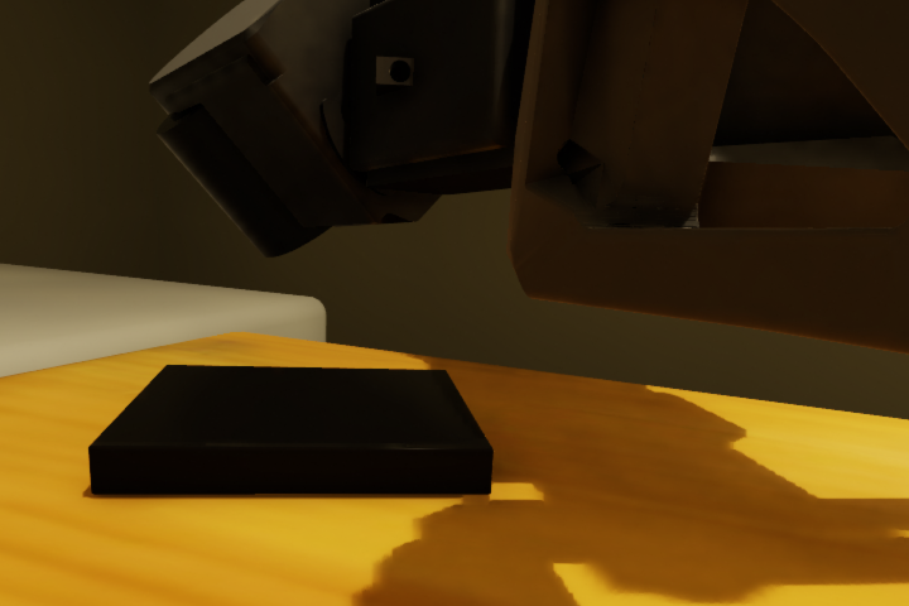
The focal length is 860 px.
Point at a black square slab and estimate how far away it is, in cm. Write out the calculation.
Location: (253, 413)
Endpoints: (105, 429), (481, 429)
Apparent span = 481 - 105 = 376 px
Actual span ~ 7.8 cm
Distance from the camera = focal length * actual span / apparent span = 860 * 7.8 / 376 = 17.8 cm
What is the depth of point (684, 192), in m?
0.111
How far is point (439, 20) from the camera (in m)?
0.299
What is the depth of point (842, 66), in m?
0.071
